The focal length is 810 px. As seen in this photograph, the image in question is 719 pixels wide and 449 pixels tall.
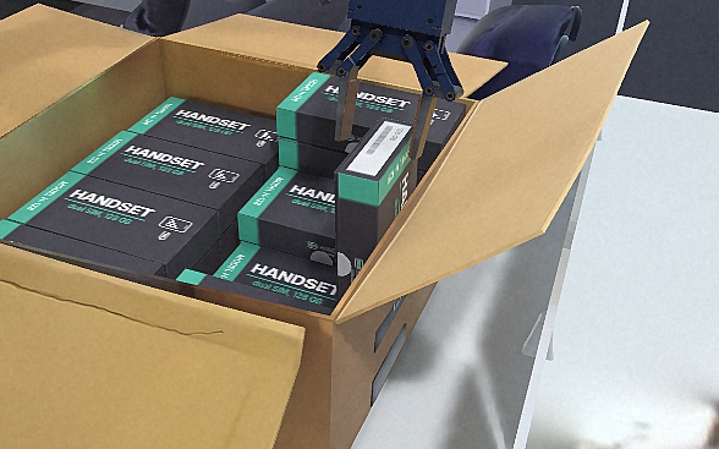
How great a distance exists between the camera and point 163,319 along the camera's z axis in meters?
0.648

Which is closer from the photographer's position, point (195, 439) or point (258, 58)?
point (195, 439)

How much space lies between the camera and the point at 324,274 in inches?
34.61

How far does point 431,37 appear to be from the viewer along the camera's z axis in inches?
26.01

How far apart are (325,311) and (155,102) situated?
0.483 metres

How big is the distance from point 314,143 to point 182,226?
18.0 cm

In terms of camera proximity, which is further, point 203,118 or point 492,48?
point 492,48

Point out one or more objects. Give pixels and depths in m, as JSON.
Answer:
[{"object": "closed black box", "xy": [307, 160], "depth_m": 0.954}]

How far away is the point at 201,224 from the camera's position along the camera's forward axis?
0.878 meters

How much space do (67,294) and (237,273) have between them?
23.2 centimetres

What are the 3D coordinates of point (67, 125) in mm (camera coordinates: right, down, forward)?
(-342, -116, 950)

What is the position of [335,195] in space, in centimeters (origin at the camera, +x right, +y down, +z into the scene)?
(-2.1, -2.5, 69.6)

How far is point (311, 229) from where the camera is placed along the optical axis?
2.875 ft

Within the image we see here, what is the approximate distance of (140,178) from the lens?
3.112 ft

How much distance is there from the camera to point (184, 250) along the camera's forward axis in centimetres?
84.9

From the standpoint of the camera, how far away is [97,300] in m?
0.666

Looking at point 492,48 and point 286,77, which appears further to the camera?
point 492,48

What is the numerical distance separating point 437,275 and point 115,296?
0.905 ft
